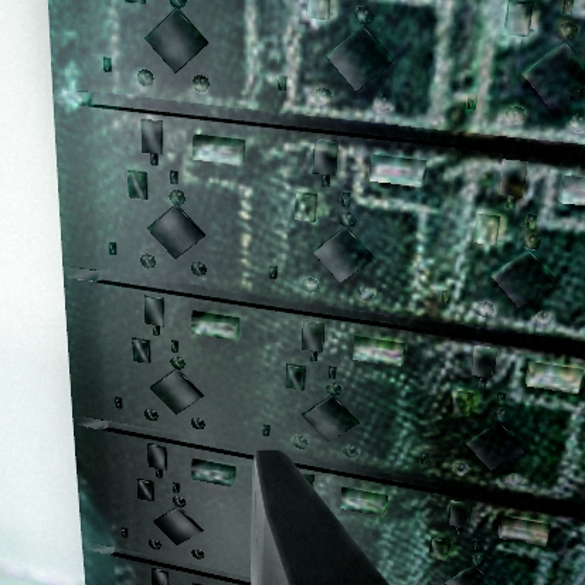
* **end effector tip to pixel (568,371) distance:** 2.2 inches.
